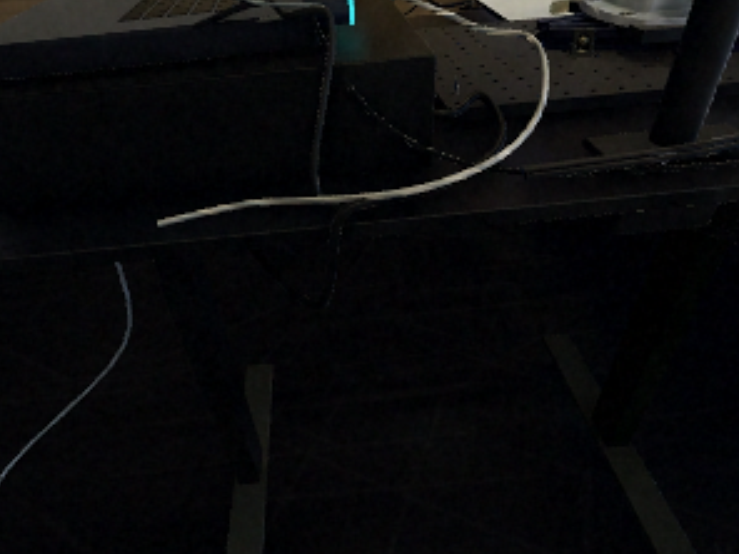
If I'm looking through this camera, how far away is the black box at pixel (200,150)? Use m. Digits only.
0.379

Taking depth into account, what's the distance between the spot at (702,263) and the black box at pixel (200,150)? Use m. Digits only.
0.766

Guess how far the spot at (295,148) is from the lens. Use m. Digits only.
0.388

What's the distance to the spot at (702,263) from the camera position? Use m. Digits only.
0.799

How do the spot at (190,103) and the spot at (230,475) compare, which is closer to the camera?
spot at (190,103)

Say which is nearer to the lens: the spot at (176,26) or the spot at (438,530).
spot at (176,26)

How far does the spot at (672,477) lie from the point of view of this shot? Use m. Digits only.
1.144

